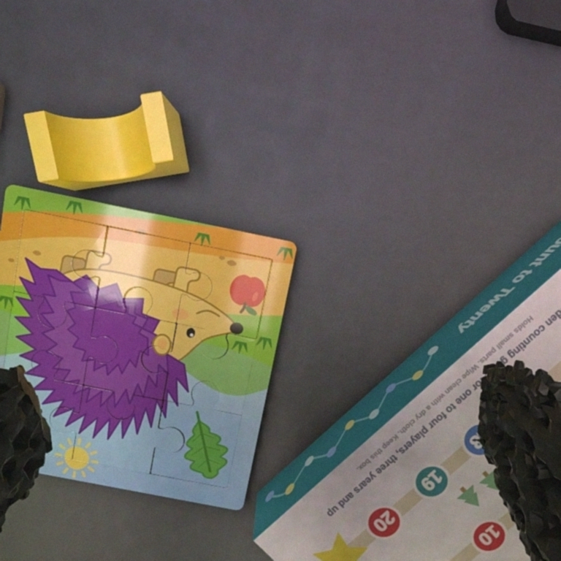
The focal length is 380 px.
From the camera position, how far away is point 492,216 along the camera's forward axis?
0.629 ft

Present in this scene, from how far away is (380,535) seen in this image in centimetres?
17.4

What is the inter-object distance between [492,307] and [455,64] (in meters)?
0.116

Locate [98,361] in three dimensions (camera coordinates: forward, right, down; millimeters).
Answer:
(193, -91, 41)

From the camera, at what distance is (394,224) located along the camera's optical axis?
7.56 inches

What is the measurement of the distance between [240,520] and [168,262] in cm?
14.5

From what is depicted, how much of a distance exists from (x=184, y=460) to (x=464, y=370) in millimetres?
144

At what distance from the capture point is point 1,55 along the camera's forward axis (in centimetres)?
18.3

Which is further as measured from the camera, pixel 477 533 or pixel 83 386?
pixel 83 386

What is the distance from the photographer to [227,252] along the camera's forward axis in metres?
0.188

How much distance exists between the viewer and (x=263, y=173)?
0.189 m

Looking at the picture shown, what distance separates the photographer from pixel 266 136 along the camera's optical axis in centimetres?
18.7

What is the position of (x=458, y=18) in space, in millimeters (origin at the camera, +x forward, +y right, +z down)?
(182, 84, -124)

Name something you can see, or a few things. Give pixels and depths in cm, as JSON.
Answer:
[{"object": "yellow arch block", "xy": [162, 150], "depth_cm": 16.0}, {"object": "hedgehog puzzle board", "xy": [23, 198], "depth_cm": 18.5}]

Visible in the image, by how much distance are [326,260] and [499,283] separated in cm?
8.4

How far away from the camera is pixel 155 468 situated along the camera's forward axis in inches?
7.86

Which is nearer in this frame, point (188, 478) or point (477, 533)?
point (477, 533)
